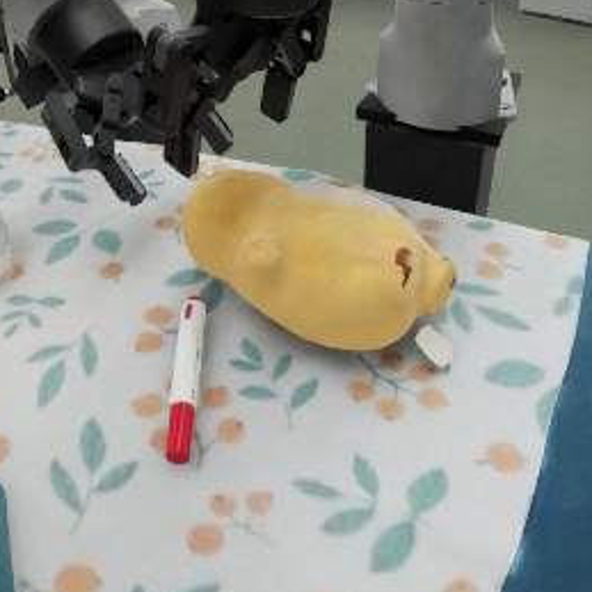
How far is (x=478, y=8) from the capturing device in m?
0.576

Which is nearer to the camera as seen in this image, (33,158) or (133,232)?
(133,232)

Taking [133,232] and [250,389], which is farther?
[133,232]

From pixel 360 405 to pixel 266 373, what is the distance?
0.224ft

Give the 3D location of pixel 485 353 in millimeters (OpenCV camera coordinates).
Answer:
(135, 41, 423)

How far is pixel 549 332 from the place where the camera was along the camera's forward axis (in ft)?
1.422

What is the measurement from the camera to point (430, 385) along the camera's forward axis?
40.4 cm

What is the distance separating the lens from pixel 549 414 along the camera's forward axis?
0.378 metres

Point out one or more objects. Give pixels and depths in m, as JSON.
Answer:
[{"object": "yellow plush toy", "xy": [248, 232], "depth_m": 0.400}]

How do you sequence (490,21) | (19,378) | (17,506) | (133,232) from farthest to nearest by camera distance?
(490,21) → (133,232) → (19,378) → (17,506)

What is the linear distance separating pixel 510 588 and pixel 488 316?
210 mm

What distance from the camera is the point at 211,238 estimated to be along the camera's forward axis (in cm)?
42.5

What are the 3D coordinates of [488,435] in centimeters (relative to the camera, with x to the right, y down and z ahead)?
(12.2, 8.8, 37.1)

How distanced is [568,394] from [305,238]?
8.23 inches

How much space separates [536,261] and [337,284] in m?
0.227

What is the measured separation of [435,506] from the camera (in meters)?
0.334

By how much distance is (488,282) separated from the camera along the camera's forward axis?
0.478m

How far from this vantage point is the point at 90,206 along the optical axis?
0.583m
